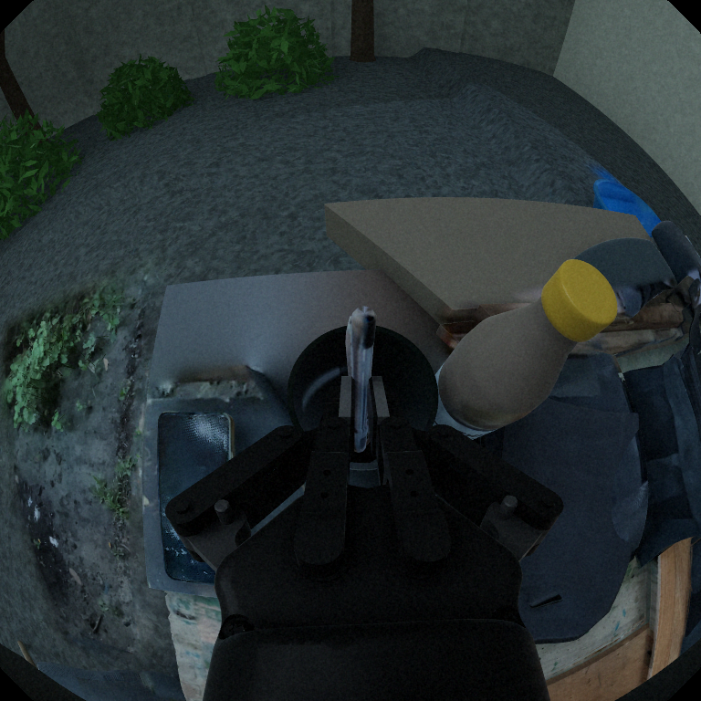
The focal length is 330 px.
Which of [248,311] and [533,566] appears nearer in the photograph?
[533,566]

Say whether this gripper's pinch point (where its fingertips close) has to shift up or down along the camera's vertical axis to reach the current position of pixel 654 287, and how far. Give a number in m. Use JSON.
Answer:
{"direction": "up", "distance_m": 0.109}

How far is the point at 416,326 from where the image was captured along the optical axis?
13.30 inches

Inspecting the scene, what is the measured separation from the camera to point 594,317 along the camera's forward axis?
0.096m

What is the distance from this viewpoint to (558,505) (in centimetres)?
8.0

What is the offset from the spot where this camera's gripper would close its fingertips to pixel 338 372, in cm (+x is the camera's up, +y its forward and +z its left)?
(0.8, 8.3, 1.5)

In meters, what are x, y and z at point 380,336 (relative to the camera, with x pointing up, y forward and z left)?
(0.009, 0.201, -0.018)

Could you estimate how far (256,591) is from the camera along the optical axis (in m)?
0.062

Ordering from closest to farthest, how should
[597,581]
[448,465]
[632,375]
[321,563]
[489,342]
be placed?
[321,563]
[448,465]
[489,342]
[597,581]
[632,375]

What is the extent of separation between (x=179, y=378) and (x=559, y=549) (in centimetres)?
41.2

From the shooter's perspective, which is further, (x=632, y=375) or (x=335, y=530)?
(x=632, y=375)

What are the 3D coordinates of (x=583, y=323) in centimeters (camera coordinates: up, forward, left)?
(1.0, 9.9, -8.7)

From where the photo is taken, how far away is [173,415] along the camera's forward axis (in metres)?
0.265

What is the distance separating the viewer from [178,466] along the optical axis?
9.81 inches

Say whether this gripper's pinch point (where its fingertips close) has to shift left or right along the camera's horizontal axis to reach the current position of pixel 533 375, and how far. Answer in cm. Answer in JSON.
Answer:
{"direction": "right", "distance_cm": 8.1}

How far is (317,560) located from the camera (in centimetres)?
6.4

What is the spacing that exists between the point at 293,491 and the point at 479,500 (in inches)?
2.79

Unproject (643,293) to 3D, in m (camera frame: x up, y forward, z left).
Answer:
(0.072, 0.290, -0.370)

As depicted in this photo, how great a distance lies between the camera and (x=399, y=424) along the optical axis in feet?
0.398

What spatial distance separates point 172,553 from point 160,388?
0.548ft

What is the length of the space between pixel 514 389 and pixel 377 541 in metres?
0.105

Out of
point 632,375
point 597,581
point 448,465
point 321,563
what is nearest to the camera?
point 321,563

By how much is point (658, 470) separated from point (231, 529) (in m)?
0.429

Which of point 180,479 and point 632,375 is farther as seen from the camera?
point 632,375

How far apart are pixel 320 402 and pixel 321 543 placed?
197 mm

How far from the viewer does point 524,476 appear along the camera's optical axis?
0.094 m

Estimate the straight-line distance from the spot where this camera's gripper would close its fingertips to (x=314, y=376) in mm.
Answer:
65
